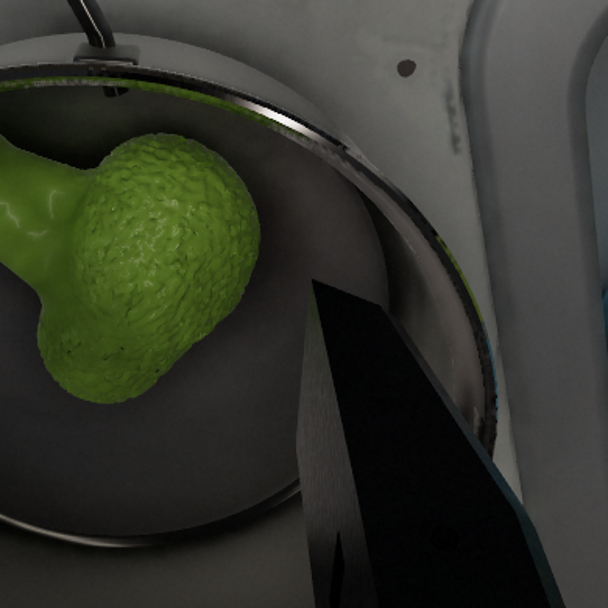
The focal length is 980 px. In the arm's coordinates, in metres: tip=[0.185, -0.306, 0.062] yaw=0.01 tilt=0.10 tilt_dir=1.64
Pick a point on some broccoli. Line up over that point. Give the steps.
Broccoli: pixel (194, 236)
Going straight down, the gripper lands at: (99, 320)
Offset right in the image ≈ 0.012 m
Offset up in the image ≈ 0.011 m
Image right, in the arm's axes = (cos(yaw), sin(yaw)) = (cos(0.01), sin(0.01)) = (1.000, 0.010)
Image up, in the arm's axes = (-sin(yaw), cos(yaw)) = (-0.010, 1.000)
Move = offset right * image right + offset up * image up = 0.012 * (1.000, 0.010) + 0.011 * (-0.010, 1.000) = (0.012, 0.011) m
Target = tip + move = (0.185, -0.306) + (0.012, 0.011) = (0.197, -0.295) m
Length of the move = sqrt(0.012^2 + 0.011^2) = 0.016 m
Lined up to begin with (within 0.02 m)? 0.016 < 0.02, so yes
